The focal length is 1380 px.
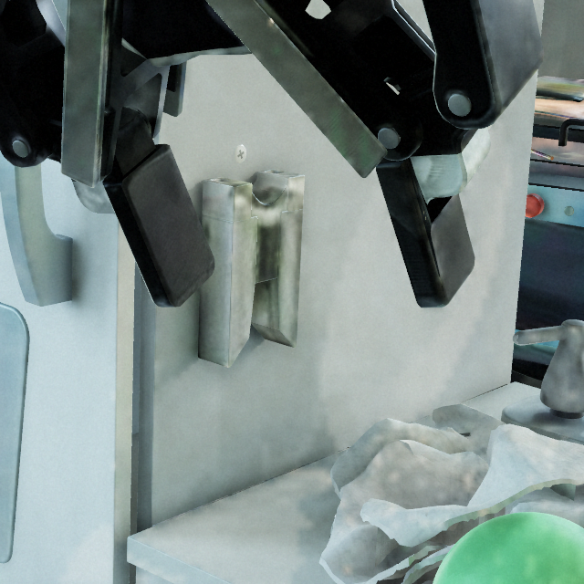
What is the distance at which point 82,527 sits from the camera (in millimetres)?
587

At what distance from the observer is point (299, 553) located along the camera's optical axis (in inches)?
22.22

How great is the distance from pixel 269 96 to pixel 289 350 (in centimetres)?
11.9

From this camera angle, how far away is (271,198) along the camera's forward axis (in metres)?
0.58

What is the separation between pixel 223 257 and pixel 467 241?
25.3 centimetres

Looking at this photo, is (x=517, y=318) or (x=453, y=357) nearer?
(x=453, y=357)

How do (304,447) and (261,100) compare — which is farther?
(304,447)

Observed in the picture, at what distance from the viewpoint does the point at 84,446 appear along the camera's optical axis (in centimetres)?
57.7

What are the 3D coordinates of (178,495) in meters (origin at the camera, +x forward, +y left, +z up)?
(0.592, 0.049, -0.087)

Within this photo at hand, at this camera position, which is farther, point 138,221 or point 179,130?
point 179,130

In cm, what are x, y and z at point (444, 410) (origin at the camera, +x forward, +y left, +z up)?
(67.0, -7.4, -5.7)

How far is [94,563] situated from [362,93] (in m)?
0.35

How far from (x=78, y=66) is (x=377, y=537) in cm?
26.4

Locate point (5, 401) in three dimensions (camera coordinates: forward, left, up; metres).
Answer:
(0.608, 0.126, -0.048)

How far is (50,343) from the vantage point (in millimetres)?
581

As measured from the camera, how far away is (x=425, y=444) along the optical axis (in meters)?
0.61

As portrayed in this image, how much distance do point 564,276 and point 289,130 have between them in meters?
1.39

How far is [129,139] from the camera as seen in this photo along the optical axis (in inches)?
13.48

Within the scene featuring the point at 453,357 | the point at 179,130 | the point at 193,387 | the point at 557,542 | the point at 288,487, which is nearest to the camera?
the point at 557,542

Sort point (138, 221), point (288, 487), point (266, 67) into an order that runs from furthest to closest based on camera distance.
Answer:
point (288, 487) → point (138, 221) → point (266, 67)

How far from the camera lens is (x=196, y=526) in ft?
1.92

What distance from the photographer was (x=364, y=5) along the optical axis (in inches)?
11.63

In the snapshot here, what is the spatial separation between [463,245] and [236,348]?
0.871ft
